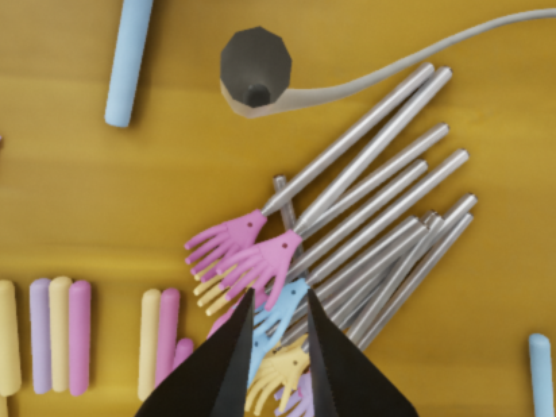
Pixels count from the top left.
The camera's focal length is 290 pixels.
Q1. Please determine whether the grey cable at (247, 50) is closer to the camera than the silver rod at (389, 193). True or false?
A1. true

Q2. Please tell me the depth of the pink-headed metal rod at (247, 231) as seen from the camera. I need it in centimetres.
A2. about 19.0 cm

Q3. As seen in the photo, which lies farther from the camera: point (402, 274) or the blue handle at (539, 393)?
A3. the blue handle at (539, 393)

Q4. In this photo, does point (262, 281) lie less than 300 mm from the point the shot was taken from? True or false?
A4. true

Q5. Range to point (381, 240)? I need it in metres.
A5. about 0.198 m

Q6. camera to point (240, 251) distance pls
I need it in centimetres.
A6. about 19.4 cm

